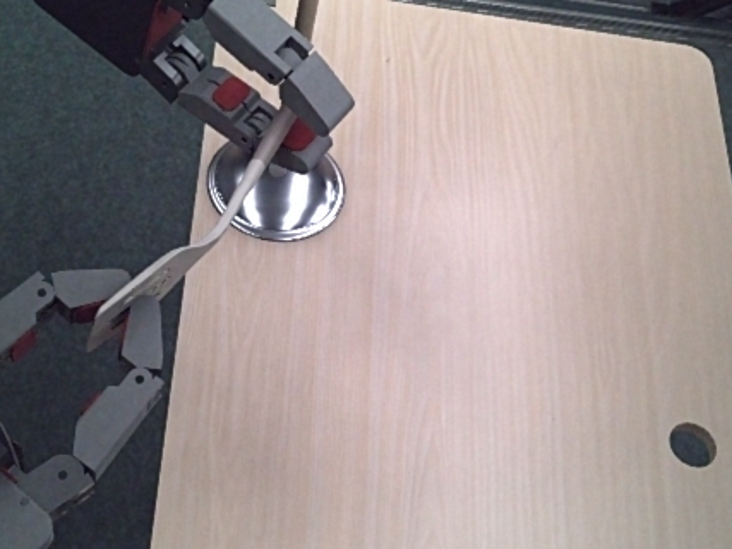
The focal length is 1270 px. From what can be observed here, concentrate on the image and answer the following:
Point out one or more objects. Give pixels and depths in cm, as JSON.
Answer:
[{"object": "slotted spatula", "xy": [162, 282], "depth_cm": 86.5}]

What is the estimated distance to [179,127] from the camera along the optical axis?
2.222m

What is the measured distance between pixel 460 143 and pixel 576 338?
26.6 centimetres

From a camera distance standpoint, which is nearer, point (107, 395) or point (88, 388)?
point (107, 395)

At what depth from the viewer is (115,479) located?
1844mm

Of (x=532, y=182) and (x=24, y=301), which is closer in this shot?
(x=24, y=301)

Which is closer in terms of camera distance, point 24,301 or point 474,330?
point 24,301

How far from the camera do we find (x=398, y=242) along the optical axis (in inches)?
52.22

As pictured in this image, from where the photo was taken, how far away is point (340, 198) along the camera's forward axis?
133.9cm

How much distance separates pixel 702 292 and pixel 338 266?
0.393m

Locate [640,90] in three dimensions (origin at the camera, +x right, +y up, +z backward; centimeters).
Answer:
(32.6, 21.9, -151.3)

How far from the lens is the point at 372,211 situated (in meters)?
1.343

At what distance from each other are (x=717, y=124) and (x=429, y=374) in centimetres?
51.7

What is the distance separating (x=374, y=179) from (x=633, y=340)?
32.1 centimetres

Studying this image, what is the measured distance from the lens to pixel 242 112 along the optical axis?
97.9 centimetres

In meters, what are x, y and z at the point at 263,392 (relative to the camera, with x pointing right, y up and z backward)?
(-0.097, -0.111, -1.202)

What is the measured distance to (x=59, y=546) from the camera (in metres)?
1.775

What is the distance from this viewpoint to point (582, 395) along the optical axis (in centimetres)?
126.3
